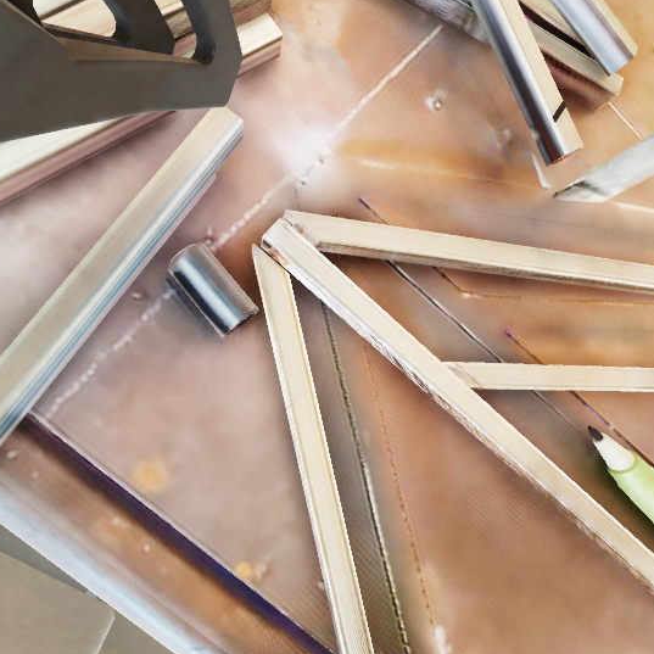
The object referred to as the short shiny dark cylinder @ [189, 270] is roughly 3.8cm long.
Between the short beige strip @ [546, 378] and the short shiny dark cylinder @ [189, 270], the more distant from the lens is the short beige strip.
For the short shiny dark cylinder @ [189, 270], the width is 1.7cm.
